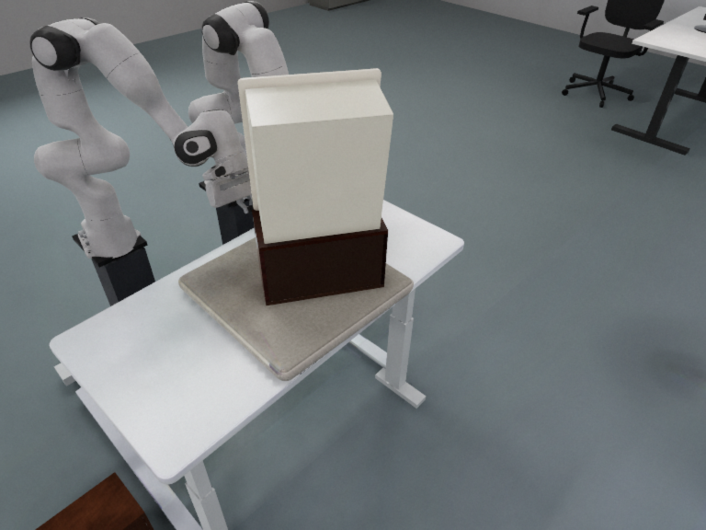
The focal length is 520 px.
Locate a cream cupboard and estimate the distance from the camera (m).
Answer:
[321,136], 1.165 m

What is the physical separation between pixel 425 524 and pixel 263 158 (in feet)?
4.84

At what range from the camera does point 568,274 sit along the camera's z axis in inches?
117.52

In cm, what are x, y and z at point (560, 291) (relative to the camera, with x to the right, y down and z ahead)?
(114.1, 14.4, 287.9)

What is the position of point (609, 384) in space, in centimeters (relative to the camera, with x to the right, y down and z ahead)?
(117.7, 54.7, 240.5)

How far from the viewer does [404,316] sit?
2055 millimetres

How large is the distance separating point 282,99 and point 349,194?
0.28 meters

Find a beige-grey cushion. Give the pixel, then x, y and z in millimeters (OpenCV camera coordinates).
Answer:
(280, 349), at (-190, 221, 1374)

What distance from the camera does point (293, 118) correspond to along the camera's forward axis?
1135 mm

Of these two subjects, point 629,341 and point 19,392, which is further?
point 629,341

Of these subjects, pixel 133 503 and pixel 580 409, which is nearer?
pixel 133 503

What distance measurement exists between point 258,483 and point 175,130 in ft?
4.42

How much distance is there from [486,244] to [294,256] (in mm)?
2036

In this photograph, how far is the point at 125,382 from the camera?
53.29 inches

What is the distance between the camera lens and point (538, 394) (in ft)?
7.74

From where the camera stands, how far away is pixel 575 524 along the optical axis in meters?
1.92

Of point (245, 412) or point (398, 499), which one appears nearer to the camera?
point (245, 412)

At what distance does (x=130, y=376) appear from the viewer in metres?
1.37

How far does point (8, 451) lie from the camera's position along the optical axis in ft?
6.94
